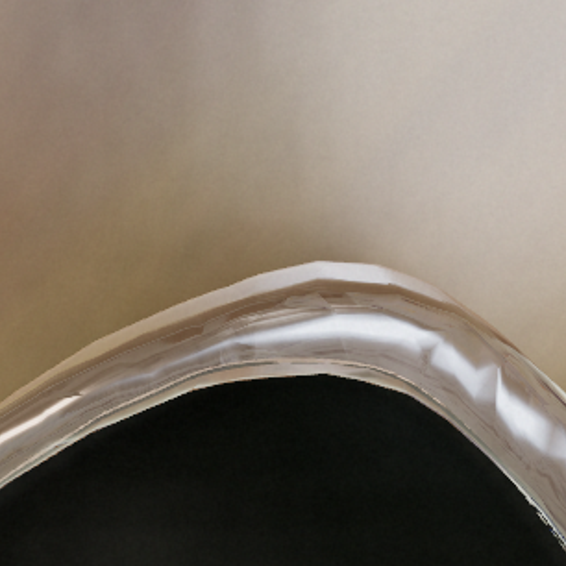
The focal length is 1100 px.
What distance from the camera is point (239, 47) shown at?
0.391 feet

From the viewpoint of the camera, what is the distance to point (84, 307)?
0.416ft

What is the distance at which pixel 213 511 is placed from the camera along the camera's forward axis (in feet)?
0.303

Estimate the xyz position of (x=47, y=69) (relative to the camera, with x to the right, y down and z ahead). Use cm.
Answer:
(-2.5, -2.3, 12.0)

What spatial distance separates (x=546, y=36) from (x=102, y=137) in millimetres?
49

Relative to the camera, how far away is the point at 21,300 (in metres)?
0.127

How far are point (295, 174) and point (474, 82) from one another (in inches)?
0.86

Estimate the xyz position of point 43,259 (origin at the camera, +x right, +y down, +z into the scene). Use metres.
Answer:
(-0.027, -0.003, 0.126)

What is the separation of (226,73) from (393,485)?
5.1 centimetres

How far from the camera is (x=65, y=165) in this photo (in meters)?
0.123

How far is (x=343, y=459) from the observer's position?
0.091 m

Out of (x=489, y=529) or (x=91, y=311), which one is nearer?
(x=489, y=529)

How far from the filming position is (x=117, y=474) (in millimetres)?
92

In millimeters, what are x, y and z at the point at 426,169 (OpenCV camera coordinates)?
(16, -12, 122)

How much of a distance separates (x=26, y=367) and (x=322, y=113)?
0.148 feet

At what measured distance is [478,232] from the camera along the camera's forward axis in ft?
0.404

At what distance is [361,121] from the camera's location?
121 mm

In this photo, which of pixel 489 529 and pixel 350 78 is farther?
pixel 350 78

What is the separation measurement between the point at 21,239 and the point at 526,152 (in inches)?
2.24

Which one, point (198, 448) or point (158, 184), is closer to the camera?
point (198, 448)
